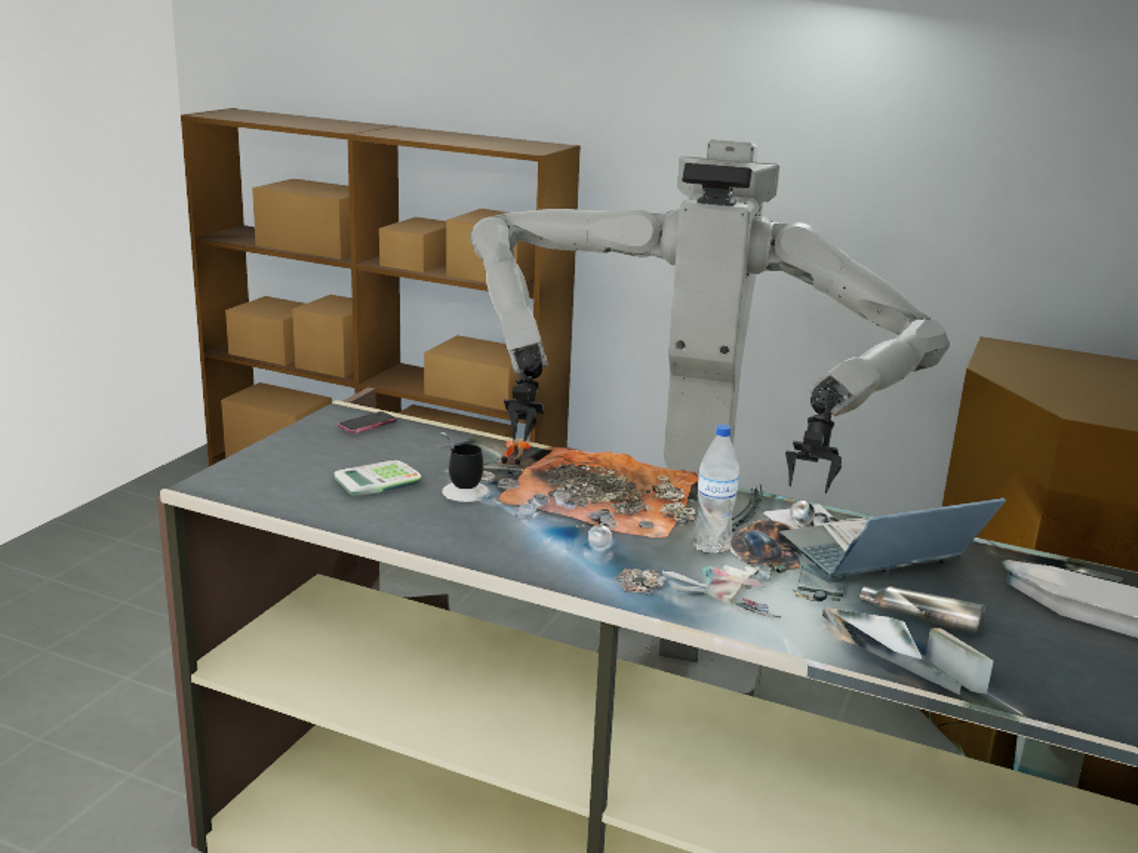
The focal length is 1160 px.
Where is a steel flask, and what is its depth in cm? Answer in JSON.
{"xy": [938, 610], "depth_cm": 225.8}
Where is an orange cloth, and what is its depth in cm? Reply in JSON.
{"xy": [642, 477], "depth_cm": 288.3}
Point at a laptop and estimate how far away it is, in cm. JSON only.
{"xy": [879, 547], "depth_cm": 235.3}
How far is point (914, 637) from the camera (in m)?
2.238
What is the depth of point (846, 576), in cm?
245.3
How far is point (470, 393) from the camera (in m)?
4.558
